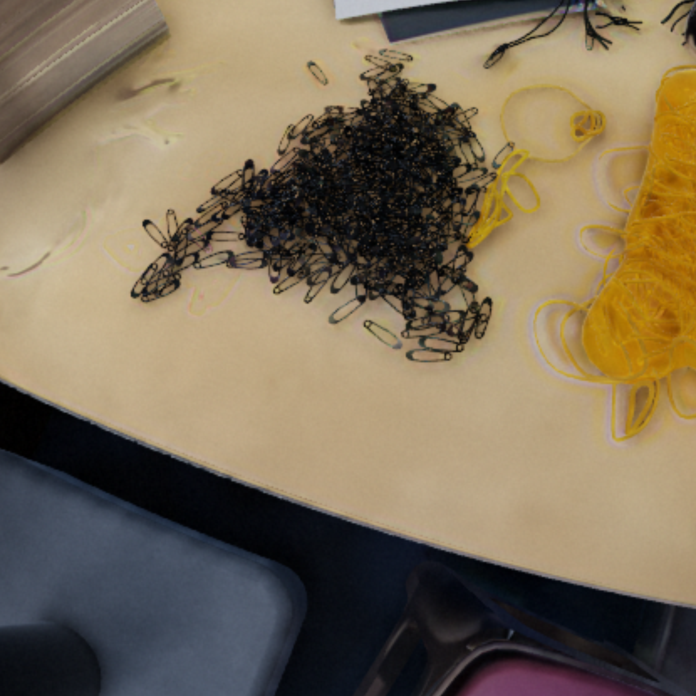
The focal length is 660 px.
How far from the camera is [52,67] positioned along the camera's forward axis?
11.81 inches

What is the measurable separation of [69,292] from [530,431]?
0.712 feet

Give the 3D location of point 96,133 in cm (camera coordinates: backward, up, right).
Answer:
(-32.1, 11.3, -13.5)

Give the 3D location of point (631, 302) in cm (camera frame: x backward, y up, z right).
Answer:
(-27.1, 1.7, 12.4)

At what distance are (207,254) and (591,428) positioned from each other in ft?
0.614

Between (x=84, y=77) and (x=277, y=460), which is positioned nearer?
(x=277, y=460)

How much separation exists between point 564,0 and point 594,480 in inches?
10.68

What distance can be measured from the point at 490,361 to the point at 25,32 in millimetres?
271

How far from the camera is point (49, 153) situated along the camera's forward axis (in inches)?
12.55

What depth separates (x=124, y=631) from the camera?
689 mm

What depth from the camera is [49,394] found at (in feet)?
0.905

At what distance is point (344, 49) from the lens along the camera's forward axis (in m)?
0.333

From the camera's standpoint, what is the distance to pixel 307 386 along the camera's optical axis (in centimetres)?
27.5

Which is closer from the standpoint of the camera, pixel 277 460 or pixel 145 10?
pixel 277 460

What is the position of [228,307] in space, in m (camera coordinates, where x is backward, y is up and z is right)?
(-0.287, 0.017, -0.053)

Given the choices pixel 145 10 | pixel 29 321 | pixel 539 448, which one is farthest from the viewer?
pixel 145 10

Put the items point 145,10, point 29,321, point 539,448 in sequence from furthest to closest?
point 145,10, point 29,321, point 539,448

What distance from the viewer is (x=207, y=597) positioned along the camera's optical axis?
70.3 centimetres

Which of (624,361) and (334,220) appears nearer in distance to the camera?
(624,361)

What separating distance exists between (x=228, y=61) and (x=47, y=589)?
65.6 centimetres

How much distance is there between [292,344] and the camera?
281mm

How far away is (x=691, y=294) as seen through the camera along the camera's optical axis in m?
0.268

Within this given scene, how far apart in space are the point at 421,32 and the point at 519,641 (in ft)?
1.533
